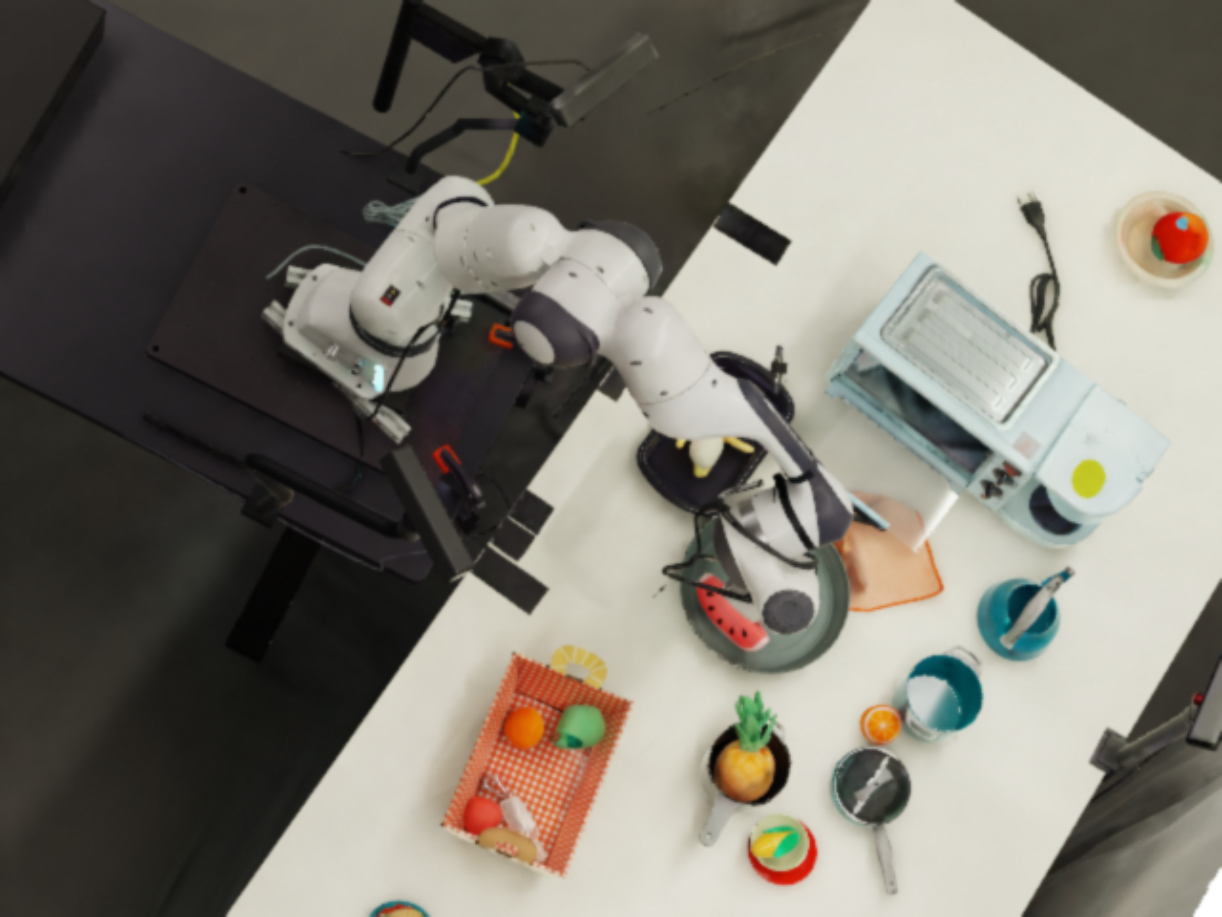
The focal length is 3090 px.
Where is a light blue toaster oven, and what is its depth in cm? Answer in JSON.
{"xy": [1039, 486], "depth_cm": 452.7}
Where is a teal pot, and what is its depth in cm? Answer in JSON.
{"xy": [946, 690], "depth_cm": 444.2}
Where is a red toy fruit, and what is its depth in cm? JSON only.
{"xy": [1179, 237], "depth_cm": 467.1}
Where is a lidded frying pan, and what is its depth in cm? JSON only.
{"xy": [867, 774], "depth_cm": 433.9}
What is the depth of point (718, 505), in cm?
396.7
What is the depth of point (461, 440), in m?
4.468
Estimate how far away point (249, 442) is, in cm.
440.0
